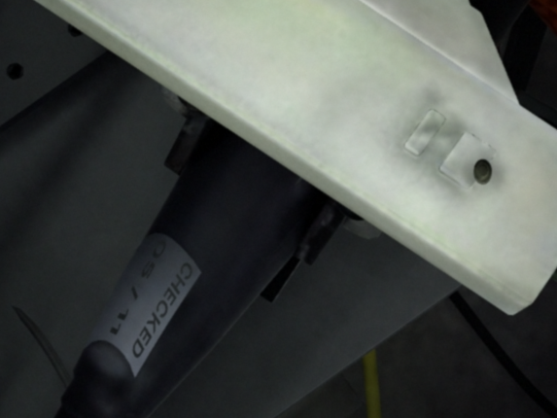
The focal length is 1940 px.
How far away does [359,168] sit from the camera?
416 mm

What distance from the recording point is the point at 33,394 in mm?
658

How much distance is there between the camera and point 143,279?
0.595 m

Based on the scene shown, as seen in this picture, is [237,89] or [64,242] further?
[64,242]

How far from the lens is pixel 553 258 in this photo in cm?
41.5

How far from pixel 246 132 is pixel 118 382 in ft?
0.603

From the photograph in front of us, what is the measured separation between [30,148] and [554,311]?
80.0 centimetres

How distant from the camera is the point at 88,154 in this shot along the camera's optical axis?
667 mm

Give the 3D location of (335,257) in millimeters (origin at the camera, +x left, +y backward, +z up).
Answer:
(-20, -664, -16)

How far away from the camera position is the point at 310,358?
660 mm

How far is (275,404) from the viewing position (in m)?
0.658

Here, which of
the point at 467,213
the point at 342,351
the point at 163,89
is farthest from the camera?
the point at 342,351

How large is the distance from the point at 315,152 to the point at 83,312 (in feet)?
0.856

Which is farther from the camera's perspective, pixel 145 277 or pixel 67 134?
pixel 67 134

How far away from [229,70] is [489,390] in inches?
39.76

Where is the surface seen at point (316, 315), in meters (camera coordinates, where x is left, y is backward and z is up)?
(-0.013, -0.662, -0.036)

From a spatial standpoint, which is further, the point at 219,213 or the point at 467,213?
the point at 219,213

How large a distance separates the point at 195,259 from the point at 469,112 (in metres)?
0.188

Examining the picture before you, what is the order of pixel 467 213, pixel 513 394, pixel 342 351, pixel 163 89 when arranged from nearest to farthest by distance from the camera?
pixel 467 213, pixel 163 89, pixel 342 351, pixel 513 394

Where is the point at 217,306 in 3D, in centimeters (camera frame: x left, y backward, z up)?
(1.9, -59.4, -3.0)

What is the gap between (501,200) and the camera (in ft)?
1.366

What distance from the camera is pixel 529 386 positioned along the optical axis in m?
1.394

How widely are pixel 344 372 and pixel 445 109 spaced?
3.257ft
